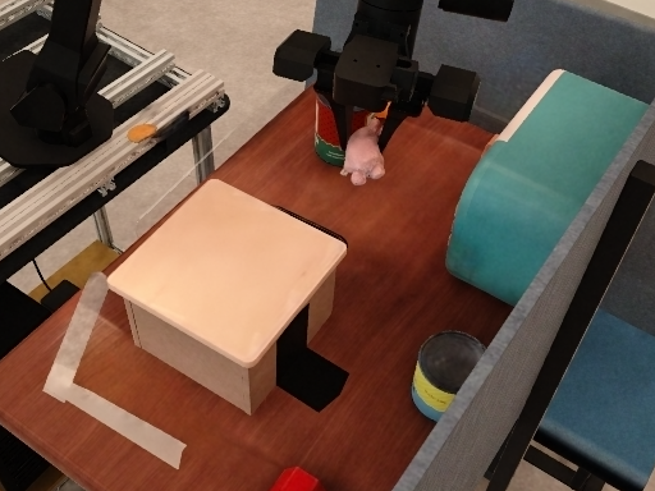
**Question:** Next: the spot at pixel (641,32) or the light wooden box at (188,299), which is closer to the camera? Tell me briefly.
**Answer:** That would be the light wooden box at (188,299).

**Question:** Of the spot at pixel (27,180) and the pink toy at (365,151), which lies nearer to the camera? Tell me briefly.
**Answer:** The pink toy at (365,151) is in front.

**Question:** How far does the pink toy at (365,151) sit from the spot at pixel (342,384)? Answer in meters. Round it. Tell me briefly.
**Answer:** Around 0.22 m, point to point.

